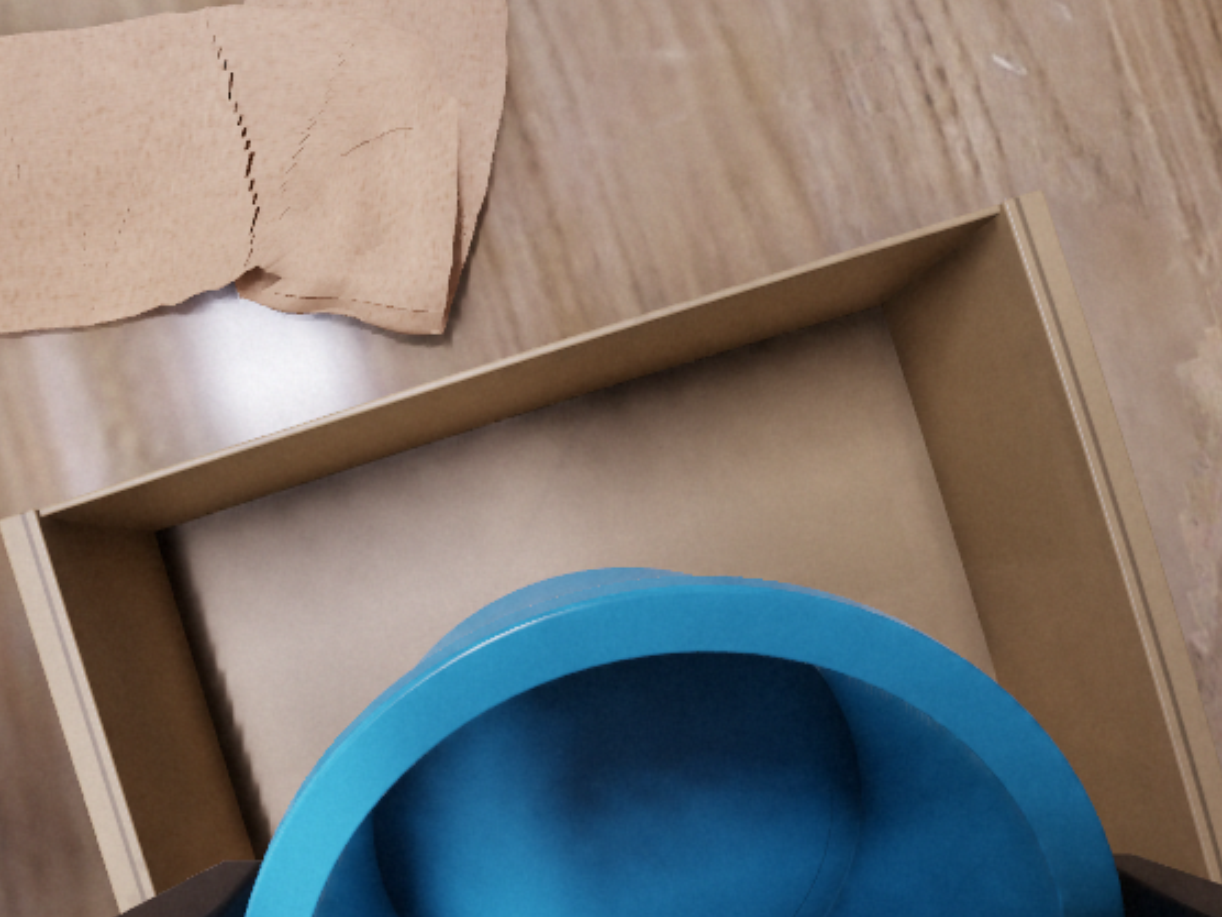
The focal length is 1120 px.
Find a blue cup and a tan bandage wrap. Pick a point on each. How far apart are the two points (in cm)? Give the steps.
Blue cup: pixel (629, 891), depth ~ 13.5 cm
Tan bandage wrap: pixel (310, 84), depth ~ 27.4 cm
Gap across the image ~ 17.3 cm
Depth gap = 27.4 - 13.5 = 13.9 cm
Distance = sqrt(gap across the image**2 + depth gap**2) = sqrt(17.3**2 + 13.9**2) = 22.2 cm
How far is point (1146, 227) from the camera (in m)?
0.275
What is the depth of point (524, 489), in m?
0.276
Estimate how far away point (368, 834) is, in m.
0.128
